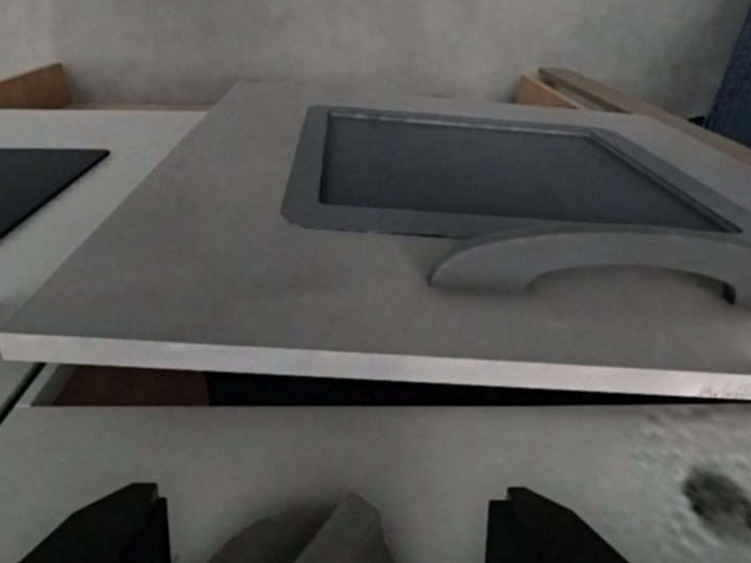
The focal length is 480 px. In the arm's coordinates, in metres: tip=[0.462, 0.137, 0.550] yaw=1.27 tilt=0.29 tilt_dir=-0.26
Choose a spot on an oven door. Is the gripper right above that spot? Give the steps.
Oven door: at (243, 214)
Spot straight below the gripper: (342, 45)
Gap right in the image ≈ -0.036 m
Gap up in the image ≈ 0.001 m
Image right, in the arm's axes = (cos(yaw), sin(yaw)) = (cos(1.27), sin(1.27)) = (0.296, 0.955)
Image up, in the arm's axes = (-sin(yaw), cos(yaw)) = (-0.955, 0.296)
Move = gap right * image right + gap up * image up = -0.036 * (0.296, 0.955) + 0.001 * (-0.955, 0.296) = (-0.012, -0.034) m
Target = tip + move = (0.462, 0.137) + (-0.012, -0.034) = (0.450, 0.103) m
Length of the move = sqrt((-0.012)^2 + (-0.034)^2) = 0.036 m
Lined up (within 0.02 m)? 0.036 >= 0.02, so no
